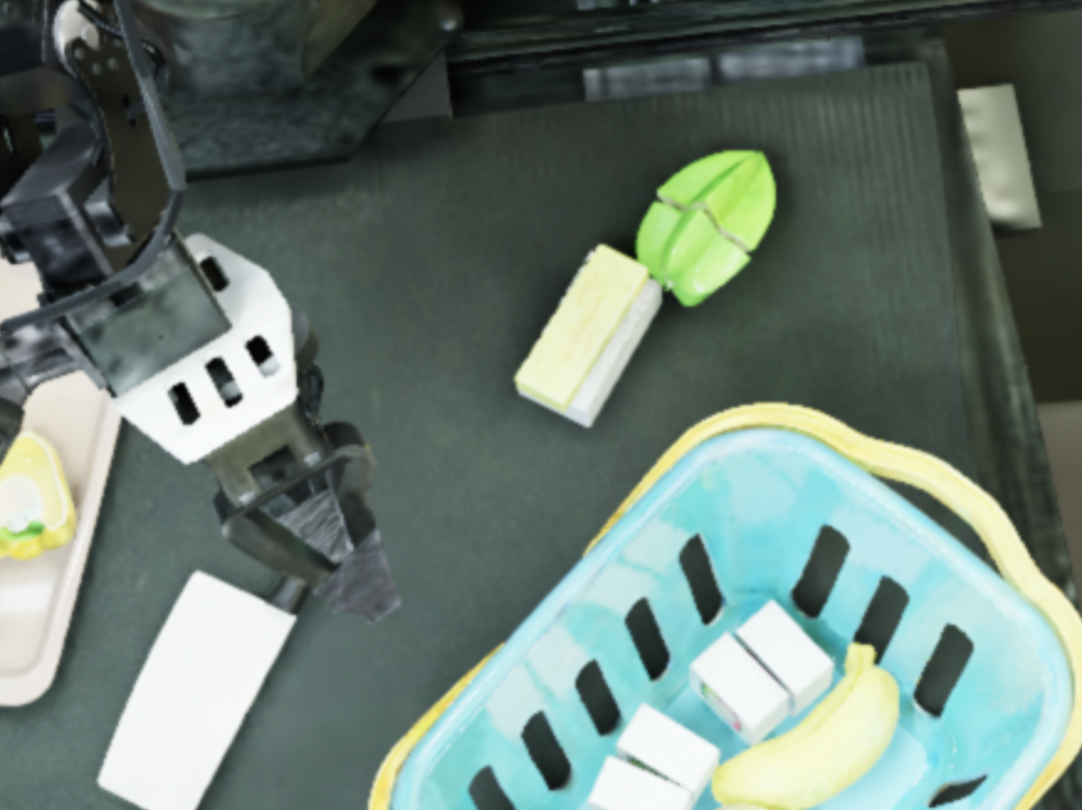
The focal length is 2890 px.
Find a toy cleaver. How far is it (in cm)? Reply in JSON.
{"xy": [176, 739], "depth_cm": 125.9}
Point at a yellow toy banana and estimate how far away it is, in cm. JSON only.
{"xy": [831, 769], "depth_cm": 118.1}
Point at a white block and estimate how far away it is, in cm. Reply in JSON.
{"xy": [665, 747], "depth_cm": 118.7}
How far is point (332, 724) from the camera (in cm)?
125.7
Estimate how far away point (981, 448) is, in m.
1.26
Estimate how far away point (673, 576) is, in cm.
118.3
